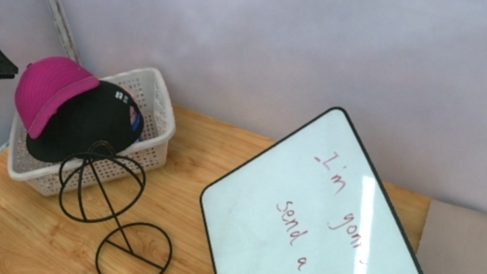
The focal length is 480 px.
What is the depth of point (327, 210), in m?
0.676
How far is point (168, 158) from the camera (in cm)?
102.6
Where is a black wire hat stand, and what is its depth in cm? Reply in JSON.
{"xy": [87, 157], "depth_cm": 70.0}
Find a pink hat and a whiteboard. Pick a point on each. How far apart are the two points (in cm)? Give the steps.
Pink hat: pixel (50, 79), depth: about 89.8 cm
Whiteboard: pixel (296, 253), depth: about 67.4 cm
Difference in the image plane: about 50.2 cm
Depth difference = 89.8 - 67.4 = 22.4 cm
Total distance = sqrt(difference in the image plane^2 + depth difference^2) = sqrt(50.2^2 + 22.4^2) = 55.0 cm
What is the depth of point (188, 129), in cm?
108.7
